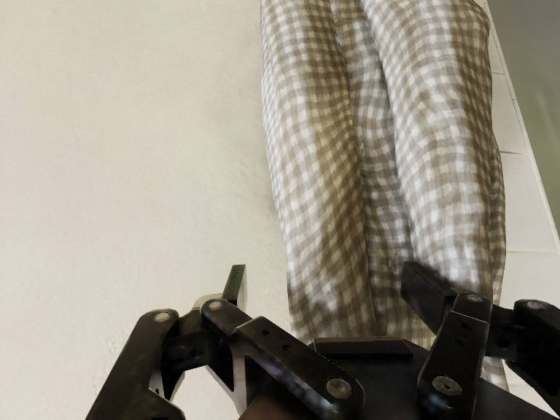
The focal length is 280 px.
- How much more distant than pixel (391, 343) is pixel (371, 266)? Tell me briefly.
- Close to 6.8 centimetres.
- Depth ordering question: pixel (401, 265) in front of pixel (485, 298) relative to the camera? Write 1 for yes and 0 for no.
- 0
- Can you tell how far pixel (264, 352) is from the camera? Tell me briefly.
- That's 7.8 centimetres.
